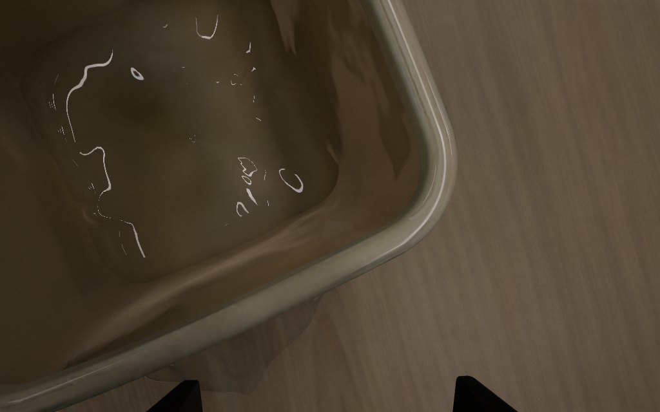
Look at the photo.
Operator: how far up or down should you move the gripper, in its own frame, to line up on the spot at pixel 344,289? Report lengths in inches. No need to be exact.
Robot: 3 down
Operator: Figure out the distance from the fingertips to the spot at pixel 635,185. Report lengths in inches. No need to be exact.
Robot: 10
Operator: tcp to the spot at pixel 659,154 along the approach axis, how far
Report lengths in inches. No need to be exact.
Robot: 8
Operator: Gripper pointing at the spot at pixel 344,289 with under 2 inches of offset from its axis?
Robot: no
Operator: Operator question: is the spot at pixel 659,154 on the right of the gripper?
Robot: yes
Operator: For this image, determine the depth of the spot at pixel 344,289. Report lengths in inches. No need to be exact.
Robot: 12
